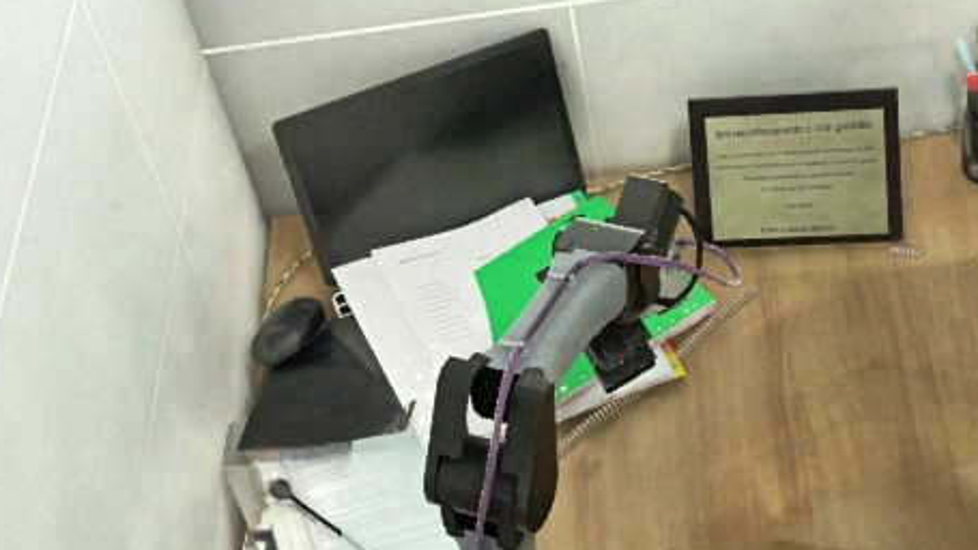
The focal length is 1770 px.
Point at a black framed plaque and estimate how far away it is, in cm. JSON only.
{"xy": [740, 196], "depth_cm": 204.6}
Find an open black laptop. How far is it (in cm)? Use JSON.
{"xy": [405, 166], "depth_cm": 207.4}
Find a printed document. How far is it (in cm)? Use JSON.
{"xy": [314, 544], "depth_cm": 181.6}
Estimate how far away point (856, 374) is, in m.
1.91
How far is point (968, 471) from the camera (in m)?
1.80
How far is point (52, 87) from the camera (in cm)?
155.5
